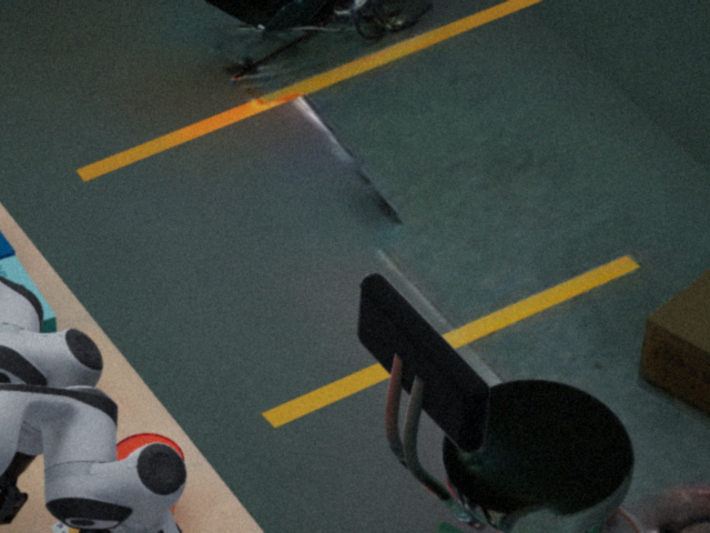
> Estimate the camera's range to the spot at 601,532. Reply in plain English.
The depth is 5.21 meters.
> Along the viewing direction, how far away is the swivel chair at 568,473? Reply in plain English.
I'd say 4.70 meters.
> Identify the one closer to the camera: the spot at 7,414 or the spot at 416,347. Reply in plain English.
The spot at 7,414 is in front.
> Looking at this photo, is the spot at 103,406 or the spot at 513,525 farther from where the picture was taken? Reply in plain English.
The spot at 513,525 is further.
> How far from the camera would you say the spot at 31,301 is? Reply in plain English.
Somewhere near 4.08 meters.
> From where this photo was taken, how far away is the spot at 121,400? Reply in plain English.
The depth is 4.56 meters.
